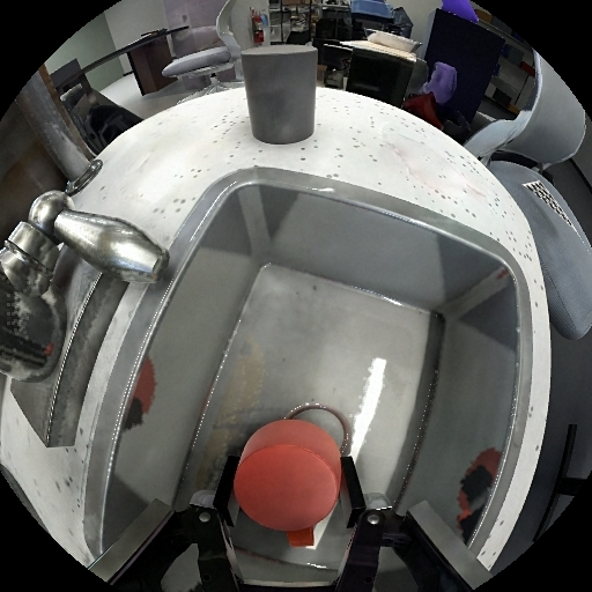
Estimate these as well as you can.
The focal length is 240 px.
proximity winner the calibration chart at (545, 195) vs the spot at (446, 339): spot at (446, 339)
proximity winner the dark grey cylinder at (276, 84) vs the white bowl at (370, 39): dark grey cylinder
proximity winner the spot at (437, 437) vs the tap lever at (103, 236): tap lever at (103, 236)
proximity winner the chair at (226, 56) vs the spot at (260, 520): spot at (260, 520)
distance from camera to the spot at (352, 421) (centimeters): 13.0
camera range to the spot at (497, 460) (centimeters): 5.8
